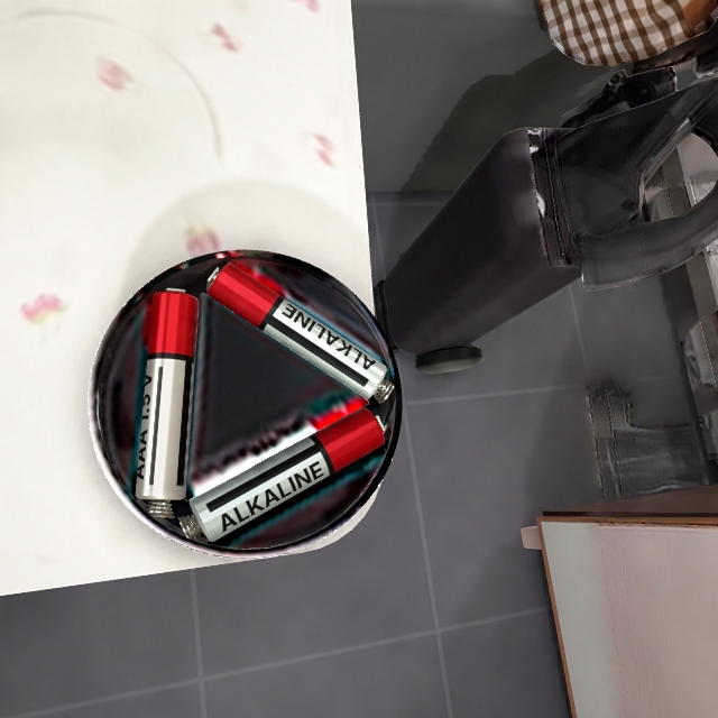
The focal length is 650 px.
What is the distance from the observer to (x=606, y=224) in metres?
0.741

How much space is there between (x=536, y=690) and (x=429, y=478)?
46.4 cm

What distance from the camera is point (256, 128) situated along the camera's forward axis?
0.573ft

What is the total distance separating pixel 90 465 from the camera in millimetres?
146

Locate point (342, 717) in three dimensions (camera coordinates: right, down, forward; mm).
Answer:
(-30, 656, 1184)

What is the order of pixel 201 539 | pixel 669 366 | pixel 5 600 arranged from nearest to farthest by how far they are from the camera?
pixel 201 539 < pixel 5 600 < pixel 669 366

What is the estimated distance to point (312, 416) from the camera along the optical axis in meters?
0.141

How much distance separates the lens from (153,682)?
112.2cm

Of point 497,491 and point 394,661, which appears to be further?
point 497,491

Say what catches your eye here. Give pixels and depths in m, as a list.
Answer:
- black upright appliance (548, 189): 0.802 m
- battery (336, 347): 0.144 m
- round puck light (244, 412): 0.137 m

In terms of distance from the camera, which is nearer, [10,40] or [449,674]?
[10,40]

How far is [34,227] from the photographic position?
0.504 ft

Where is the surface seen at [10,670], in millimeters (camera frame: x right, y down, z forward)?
(-579, 517, 1075)

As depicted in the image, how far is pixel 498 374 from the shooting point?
1420 mm

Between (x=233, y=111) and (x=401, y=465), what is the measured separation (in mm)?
1185

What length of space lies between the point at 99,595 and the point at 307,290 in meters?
1.160

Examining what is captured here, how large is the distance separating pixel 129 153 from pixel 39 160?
21mm

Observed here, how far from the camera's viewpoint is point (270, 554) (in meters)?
0.133
